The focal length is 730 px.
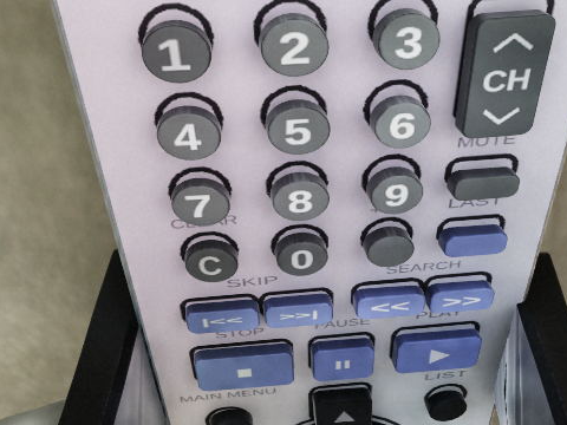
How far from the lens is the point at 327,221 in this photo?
0.082 m

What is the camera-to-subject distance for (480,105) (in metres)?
0.070

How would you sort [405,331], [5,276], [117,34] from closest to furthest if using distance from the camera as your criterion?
1. [117,34]
2. [405,331]
3. [5,276]

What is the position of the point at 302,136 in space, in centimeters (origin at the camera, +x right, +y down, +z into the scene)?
(0.2, -0.7, 7.0)

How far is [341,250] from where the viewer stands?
0.085 meters

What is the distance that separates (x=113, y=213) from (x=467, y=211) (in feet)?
0.128

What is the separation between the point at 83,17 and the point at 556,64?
4.4 centimetres

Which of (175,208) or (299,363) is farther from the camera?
(299,363)

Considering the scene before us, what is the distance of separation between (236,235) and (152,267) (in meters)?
0.011

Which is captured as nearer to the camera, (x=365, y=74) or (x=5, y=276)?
(x=365, y=74)

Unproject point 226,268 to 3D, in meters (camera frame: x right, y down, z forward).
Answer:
(-0.006, 0.006, 0.083)

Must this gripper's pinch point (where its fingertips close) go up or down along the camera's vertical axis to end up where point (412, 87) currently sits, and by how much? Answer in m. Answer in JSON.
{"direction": "up", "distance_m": 0.023}

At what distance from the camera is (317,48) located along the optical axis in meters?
0.064

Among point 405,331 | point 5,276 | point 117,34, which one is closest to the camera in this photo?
point 117,34

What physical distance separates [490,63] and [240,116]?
2.4cm

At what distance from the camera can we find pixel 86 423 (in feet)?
0.267

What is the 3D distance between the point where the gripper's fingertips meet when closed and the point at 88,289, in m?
0.048

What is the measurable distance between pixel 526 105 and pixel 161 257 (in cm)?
4.3

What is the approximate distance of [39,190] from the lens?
0.119 m

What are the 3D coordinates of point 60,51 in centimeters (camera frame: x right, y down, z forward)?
(-3.1, -2.2, 10.2)

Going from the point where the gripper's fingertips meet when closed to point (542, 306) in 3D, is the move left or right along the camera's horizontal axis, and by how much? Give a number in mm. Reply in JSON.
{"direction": "right", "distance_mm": 26}

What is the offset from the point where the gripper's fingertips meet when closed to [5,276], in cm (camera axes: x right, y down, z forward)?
(-5.8, 0.1, 2.1)

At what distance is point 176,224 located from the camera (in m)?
0.080

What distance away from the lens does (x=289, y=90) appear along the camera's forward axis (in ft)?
0.229

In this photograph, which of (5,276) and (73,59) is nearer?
(73,59)

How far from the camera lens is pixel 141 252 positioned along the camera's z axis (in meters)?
0.083

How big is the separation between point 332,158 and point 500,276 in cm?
3.0
